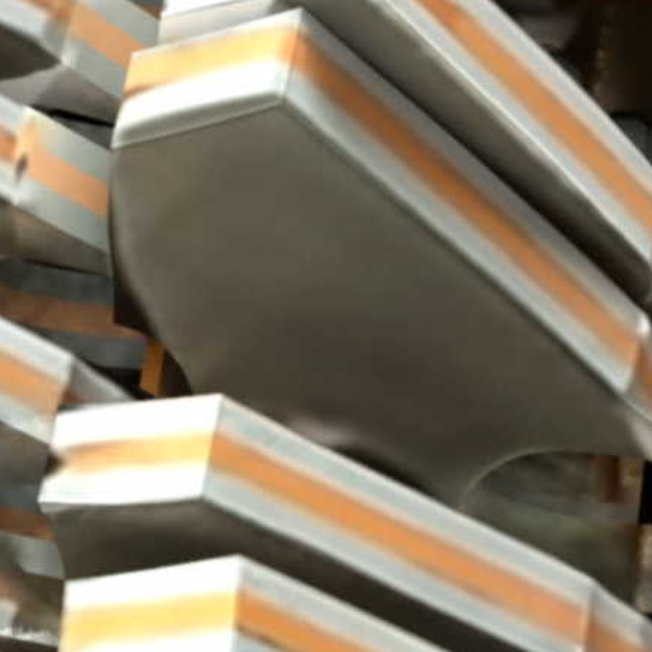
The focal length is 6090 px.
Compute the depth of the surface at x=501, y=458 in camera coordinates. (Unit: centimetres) Approx. 76.0 cm
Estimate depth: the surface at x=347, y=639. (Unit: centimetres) Approx. 67.9 cm
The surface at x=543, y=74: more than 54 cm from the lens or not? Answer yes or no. Yes
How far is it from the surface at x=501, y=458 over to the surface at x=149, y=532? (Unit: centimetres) Approx. 8.0 cm
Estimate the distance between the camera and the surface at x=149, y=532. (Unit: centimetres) Approx. 69.1 cm
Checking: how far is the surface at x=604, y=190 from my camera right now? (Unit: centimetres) Approx. 73.1 cm
